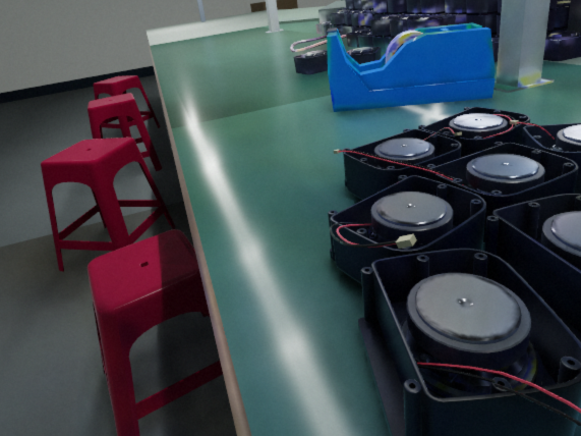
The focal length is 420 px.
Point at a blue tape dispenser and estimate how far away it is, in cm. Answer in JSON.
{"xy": [436, 78], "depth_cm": 54.4}
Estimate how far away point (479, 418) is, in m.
0.136
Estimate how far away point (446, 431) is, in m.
0.139
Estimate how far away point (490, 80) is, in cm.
53.0
